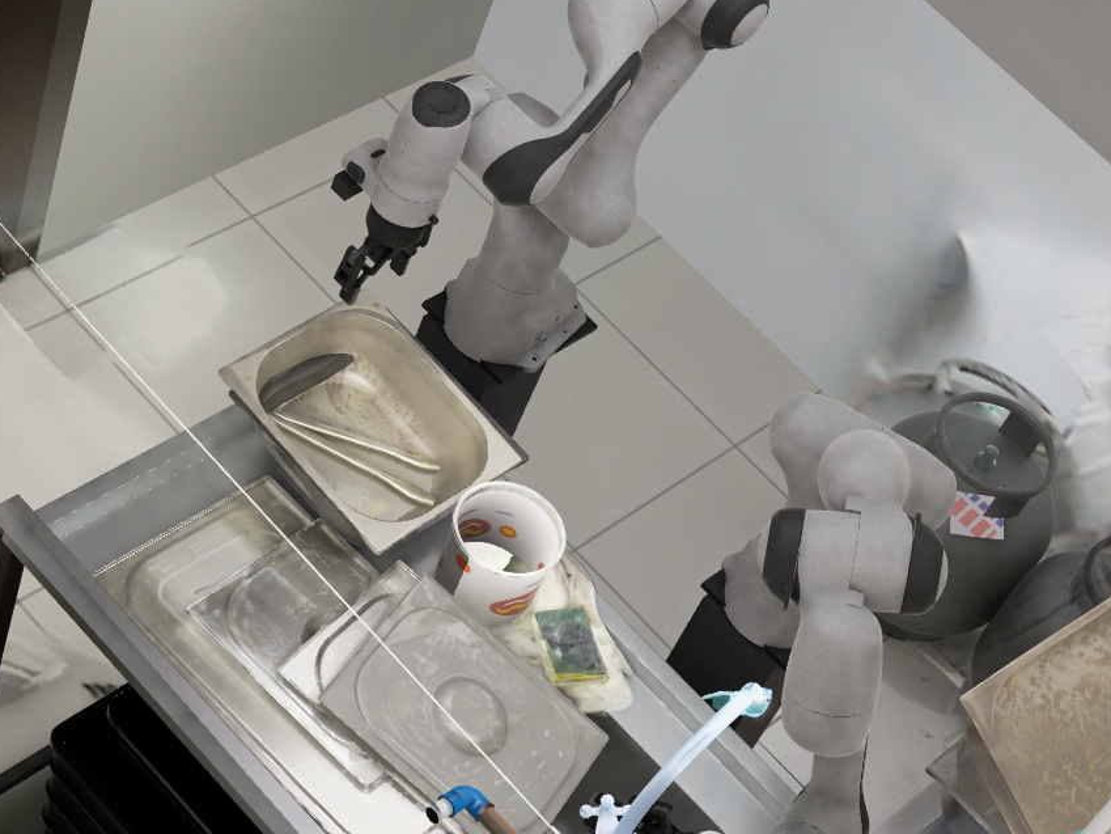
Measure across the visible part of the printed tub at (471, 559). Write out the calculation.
Actual size ≈ 14.3 cm
Edge pixels: (451, 519), (543, 579)
Size in pixels = sqrt((543 - 451)^2 + (579 - 519)^2) = 110 px
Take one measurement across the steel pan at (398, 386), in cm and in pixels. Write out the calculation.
Actual size ≈ 32.3 cm
Edge pixels: (292, 328), (450, 507)
Size in pixels = sqrt((450 - 292)^2 + (507 - 328)^2) = 239 px
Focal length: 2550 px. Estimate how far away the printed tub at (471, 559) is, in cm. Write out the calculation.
Distance from the camera = focal length * actual size / size in pixels = 2550 * 14.3 / 110 = 331.5 cm
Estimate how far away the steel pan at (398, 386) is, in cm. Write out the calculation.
Distance from the camera = focal length * actual size / size in pixels = 2550 * 32.3 / 239 = 344.6 cm
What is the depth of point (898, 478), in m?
2.992
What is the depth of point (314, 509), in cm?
335.8
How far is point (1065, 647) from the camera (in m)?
3.407
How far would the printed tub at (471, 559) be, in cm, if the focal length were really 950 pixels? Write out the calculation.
Distance from the camera = focal length * actual size / size in pixels = 950 * 14.3 / 110 = 123.5 cm
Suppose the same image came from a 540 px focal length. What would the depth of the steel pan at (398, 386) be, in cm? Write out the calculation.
Distance from the camera = focal length * actual size / size in pixels = 540 * 32.3 / 239 = 73.0 cm
